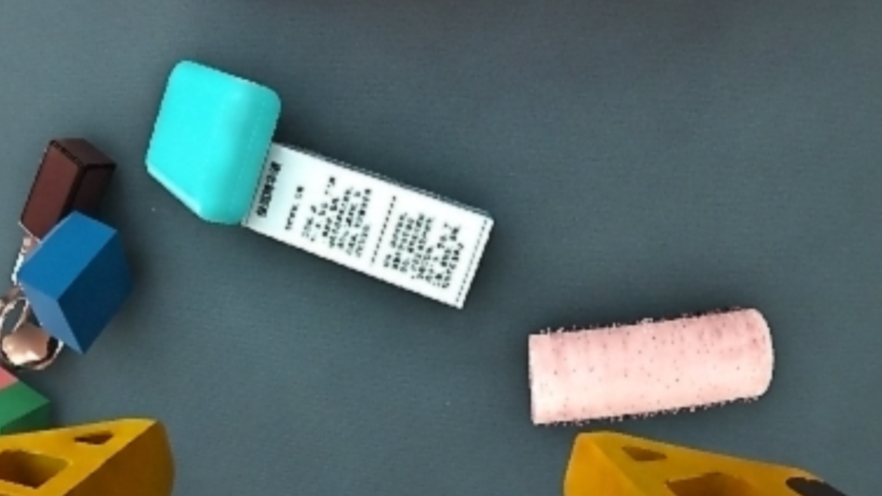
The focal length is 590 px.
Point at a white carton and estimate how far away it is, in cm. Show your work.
Location: (380, 216)
Edge pixels: (257, 183), (478, 261)
Apparent size = √((478 - 257)² + (261 - 183)²) = 234 px
Actual size ≈ 6.4 cm
Depth = focal length · actual size / apparent size = 590 · 6.4 / 234 = 16.1 cm
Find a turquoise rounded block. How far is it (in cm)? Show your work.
Location: (209, 167)
Edge pixels: (189, 205), (231, 75)
Apparent size = √((231 - 189)² + (205 - 75)²) = 137 px
Actual size ≈ 3.7 cm
Depth = focal length · actual size / apparent size = 590 · 3.7 / 137 = 15.9 cm
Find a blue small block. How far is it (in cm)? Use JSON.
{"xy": [61, 284], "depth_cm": 16.5}
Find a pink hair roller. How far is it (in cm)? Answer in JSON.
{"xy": [674, 347], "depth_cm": 14.1}
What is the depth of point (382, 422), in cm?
18.7
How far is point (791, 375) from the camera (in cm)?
15.3
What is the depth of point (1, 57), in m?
0.21
